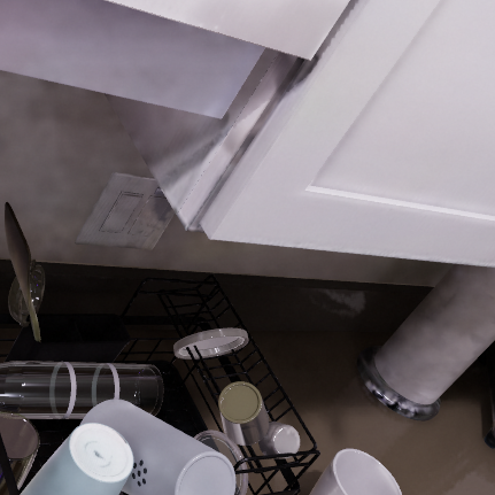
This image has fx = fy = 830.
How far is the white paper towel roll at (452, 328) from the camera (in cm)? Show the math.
Actual size ≈ 11.9 cm
Edges: (421, 302), (481, 353)
Apparent size = sqrt((481 - 421)^2 + (353 - 302)^2) = 79 px
Depth = focal length * actual size / apparent size = 830 * 11.9 / 79 = 125.0 cm
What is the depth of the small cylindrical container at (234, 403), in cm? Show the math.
Actual size ≈ 4.4 cm
Edges: (221, 420), (264, 406)
Apparent size = sqrt((264 - 221)^2 + (420 - 406)^2) = 45 px
Depth = focal length * actual size / apparent size = 830 * 4.4 / 45 = 81.2 cm
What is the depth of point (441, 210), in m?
0.72
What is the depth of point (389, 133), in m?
0.62
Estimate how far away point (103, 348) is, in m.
0.97
